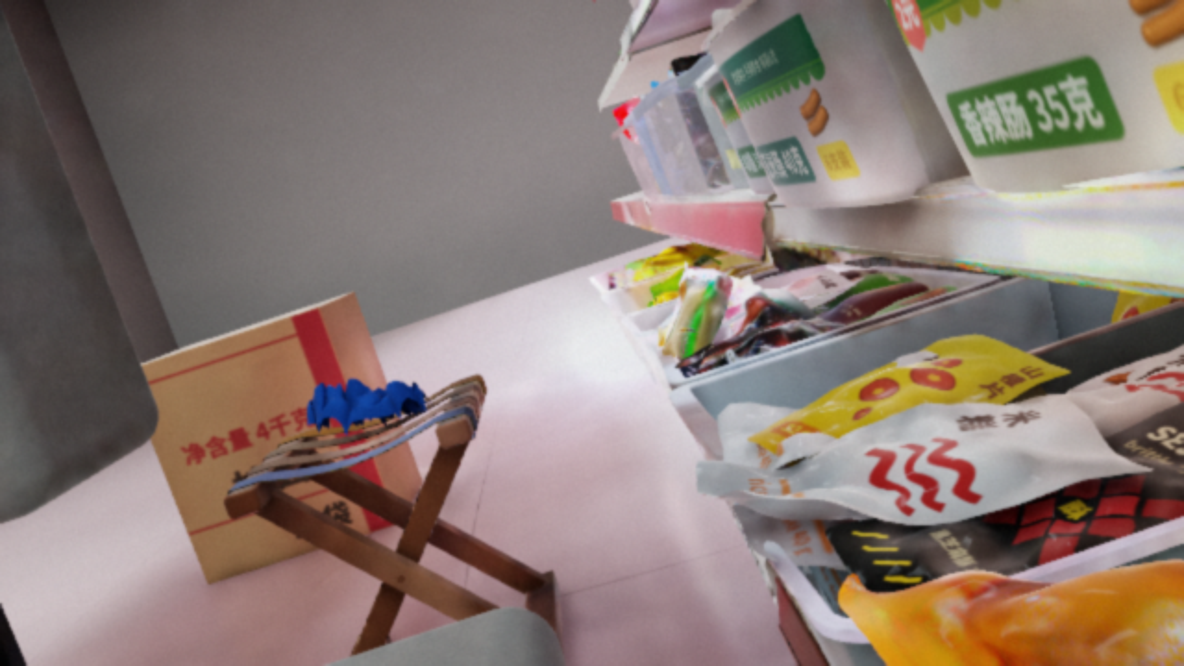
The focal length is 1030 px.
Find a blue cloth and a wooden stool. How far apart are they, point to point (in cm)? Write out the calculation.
Blue cloth: at (370, 400), depth ≈ 112.4 cm
Wooden stool: at (467, 400), depth ≈ 110.3 cm
Gap in the image plane ≈ 10.7 cm
Depth gap = 112.4 − 110.3 = 2.1 cm
Total distance = √(gap in the image plane² + depth gap²) = √(10.7² + 2.1²) = 10.9 cm
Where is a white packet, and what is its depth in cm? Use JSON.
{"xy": [925, 448], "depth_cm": 46.2}
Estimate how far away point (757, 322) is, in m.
0.967
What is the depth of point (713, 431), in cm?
69.0
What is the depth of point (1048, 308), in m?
0.868
